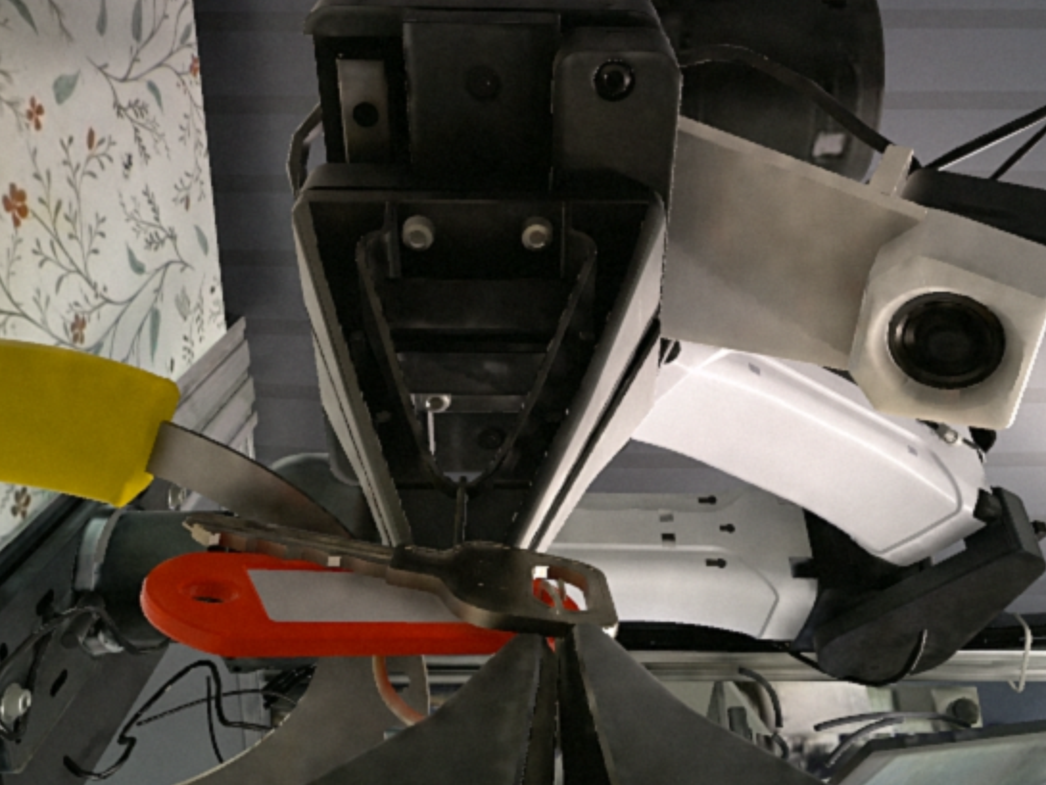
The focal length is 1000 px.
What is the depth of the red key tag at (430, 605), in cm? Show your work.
True span ≈ 4.9 cm
Opposite edges: (147, 577), (617, 625)
Span in pixels = √((617 - 147)² + (625 - 577)²) = 472 px
Distance = focal length · true span / span in pixels = 1000 · 4.9 / 472 = 10.4 cm
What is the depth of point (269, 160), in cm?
73.3
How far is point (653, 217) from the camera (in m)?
0.174
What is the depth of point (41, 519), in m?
0.462
